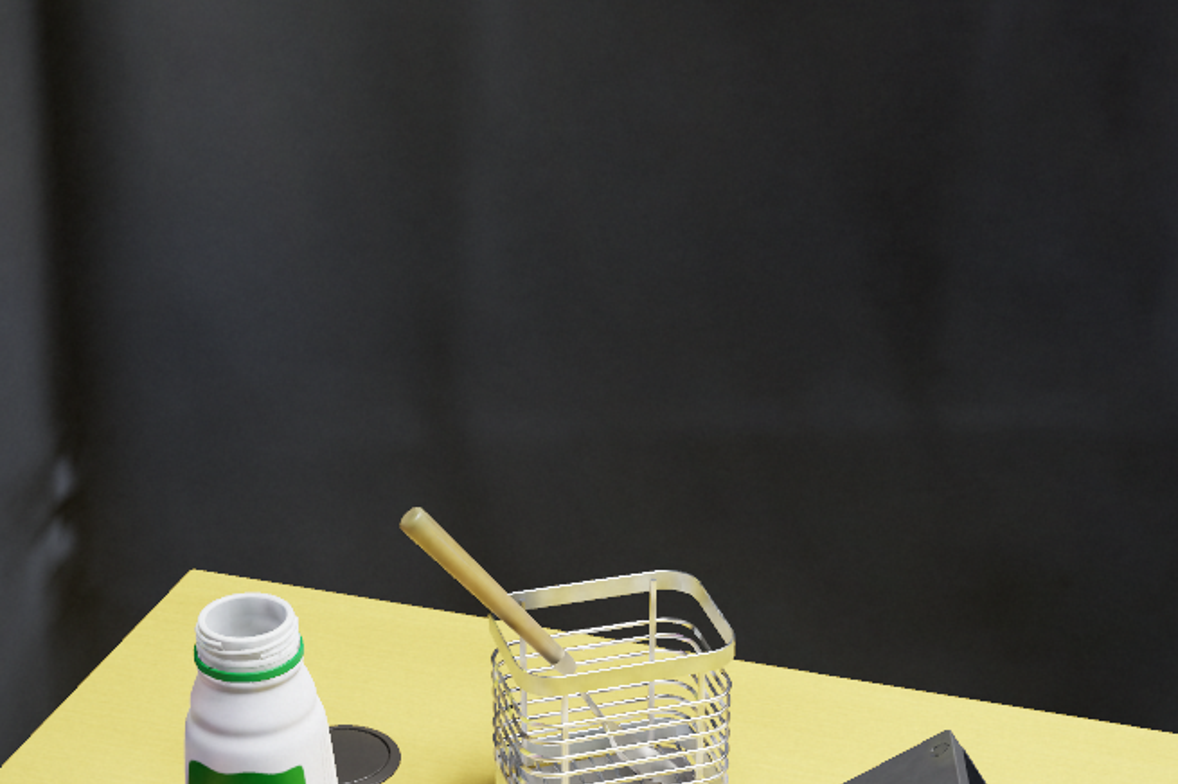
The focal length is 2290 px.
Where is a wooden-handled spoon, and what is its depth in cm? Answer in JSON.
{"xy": [533, 637], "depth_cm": 102.3}
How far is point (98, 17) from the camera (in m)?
1.438
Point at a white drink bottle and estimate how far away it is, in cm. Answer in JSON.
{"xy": [290, 775], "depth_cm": 84.2}
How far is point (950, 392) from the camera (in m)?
1.582
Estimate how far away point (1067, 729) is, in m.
1.137
